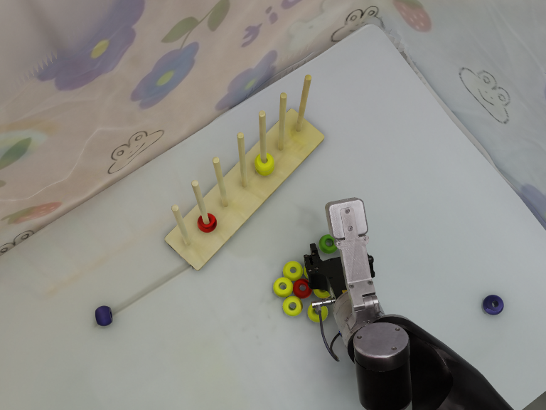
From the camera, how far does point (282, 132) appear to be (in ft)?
3.38

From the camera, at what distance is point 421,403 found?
82.8 centimetres

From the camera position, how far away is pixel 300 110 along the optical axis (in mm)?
1032

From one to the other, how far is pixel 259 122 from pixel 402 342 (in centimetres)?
32.0

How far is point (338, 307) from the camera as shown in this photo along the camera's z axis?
89.2cm

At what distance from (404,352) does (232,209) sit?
0.40m

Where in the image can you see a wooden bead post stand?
(225,204)

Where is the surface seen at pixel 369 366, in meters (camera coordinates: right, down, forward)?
(0.099, 0.167, 0.777)

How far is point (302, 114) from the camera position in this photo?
104.4 cm

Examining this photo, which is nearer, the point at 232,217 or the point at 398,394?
the point at 398,394

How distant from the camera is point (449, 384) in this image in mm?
806

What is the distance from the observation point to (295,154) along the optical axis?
111.2 centimetres

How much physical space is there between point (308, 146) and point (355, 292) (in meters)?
0.33

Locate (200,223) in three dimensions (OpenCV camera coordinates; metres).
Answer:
(-0.102, 0.027, 1.064)

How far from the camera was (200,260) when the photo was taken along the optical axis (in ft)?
3.51

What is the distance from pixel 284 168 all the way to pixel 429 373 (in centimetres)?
39.5

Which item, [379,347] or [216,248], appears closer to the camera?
[379,347]

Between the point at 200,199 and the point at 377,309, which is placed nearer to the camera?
the point at 377,309
